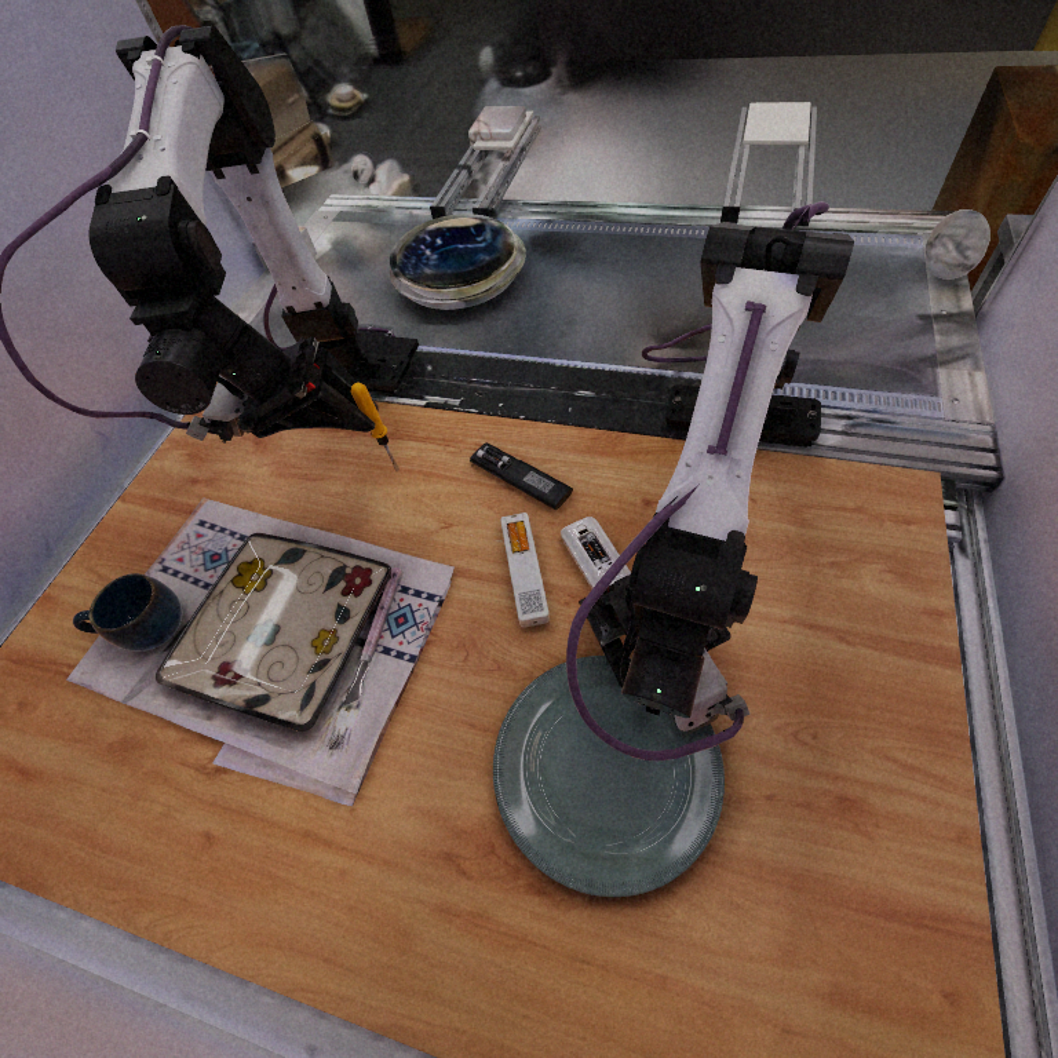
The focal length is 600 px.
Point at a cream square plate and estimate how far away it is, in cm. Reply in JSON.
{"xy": [310, 605], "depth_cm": 73.3}
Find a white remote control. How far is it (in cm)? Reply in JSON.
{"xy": [584, 526], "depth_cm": 74.2}
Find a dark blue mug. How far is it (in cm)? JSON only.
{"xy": [131, 598], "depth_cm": 75.6}
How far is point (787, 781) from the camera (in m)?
0.577
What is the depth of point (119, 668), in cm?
72.5
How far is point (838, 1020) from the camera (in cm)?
47.7
